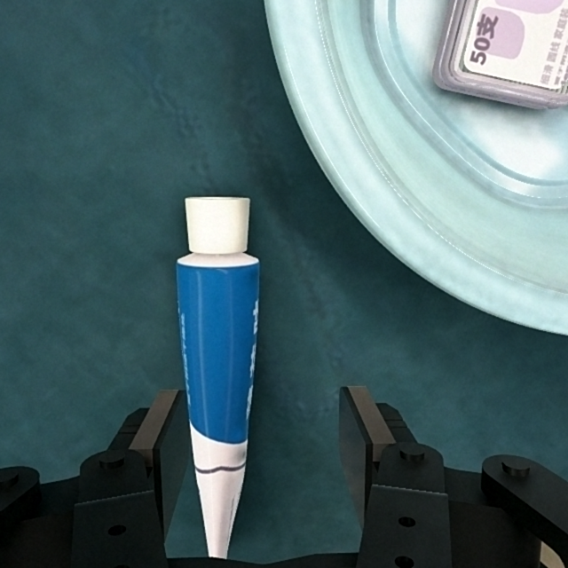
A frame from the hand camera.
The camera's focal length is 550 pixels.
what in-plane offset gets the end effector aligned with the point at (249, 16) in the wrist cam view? 0.5 cm left and 13.8 cm up
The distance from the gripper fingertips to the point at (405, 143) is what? 13.6 cm
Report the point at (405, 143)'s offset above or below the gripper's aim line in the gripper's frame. 8.1 cm up
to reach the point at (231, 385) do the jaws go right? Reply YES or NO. NO
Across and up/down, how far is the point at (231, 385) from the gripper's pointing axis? 1.5 cm left and 2.4 cm down
